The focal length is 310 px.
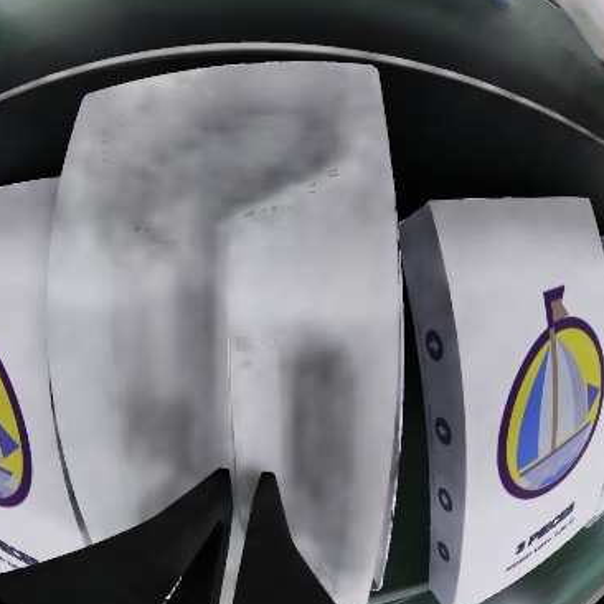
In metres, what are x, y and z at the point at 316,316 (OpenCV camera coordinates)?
(0.003, 0.003, 0.065)

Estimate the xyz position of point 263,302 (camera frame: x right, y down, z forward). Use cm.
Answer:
(-0.8, 0.0, 6.5)

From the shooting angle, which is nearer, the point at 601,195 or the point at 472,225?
the point at 472,225

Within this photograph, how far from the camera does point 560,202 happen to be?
95 mm

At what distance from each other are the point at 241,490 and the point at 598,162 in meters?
0.30

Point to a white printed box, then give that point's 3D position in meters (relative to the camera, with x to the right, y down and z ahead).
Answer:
[484, 408], at (0.059, 0.036, 0.084)

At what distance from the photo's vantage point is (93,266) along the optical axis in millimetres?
65

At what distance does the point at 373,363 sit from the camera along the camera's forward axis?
0.07 meters

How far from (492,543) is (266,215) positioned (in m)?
0.15

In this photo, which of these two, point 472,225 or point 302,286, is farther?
point 472,225

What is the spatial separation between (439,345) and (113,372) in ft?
0.32

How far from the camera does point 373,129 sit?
0.07 m

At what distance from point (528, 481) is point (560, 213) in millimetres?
113

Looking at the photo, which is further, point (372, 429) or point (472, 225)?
point (472, 225)

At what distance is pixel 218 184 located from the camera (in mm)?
84

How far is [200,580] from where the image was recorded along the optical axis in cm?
4.9

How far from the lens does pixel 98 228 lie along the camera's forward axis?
68mm

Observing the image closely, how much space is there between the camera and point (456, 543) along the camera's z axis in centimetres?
8.4
